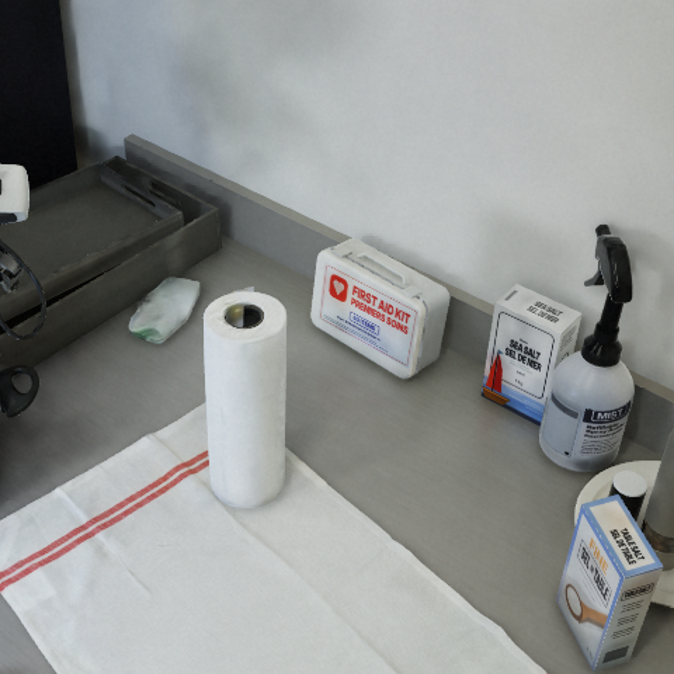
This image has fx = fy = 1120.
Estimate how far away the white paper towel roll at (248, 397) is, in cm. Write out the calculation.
Actual size ≈ 9.1 cm
Opposite edges: (206, 397), (285, 397)
Size in pixels = 285 - 206 = 79 px
Depth = focal length * actual size / size in pixels = 1120 * 9.1 / 79 = 129.0 cm
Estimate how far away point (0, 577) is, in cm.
132.3
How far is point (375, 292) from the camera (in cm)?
155.2
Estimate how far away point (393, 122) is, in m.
1.51
